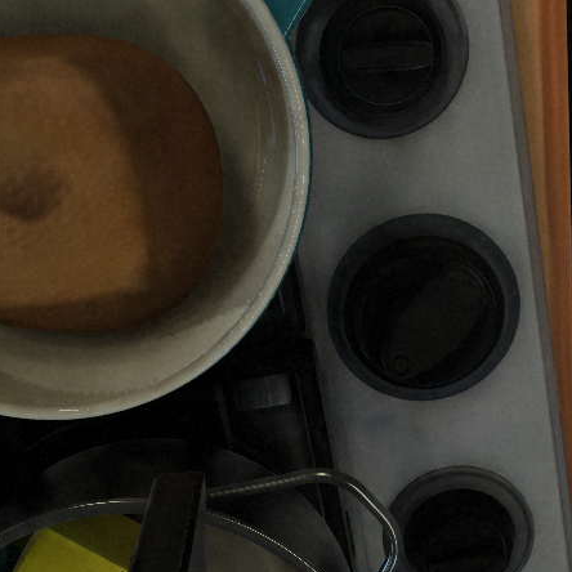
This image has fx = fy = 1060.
is it lined up with the brown toy bread within 2 in or not
True or false?
False
is it lined up with pixel x=128, y=401 within 2 in or not
True or false?
False
is it lined up with pixel x=345, y=571 within 1 in or not
True or false?
False
how much further does the gripper need to advance to be level with the brown toy bread
I need it in inches. Use a full sentence.
Along where the gripper points, the separation between its tips and the brown toy bread is 3.6 in.
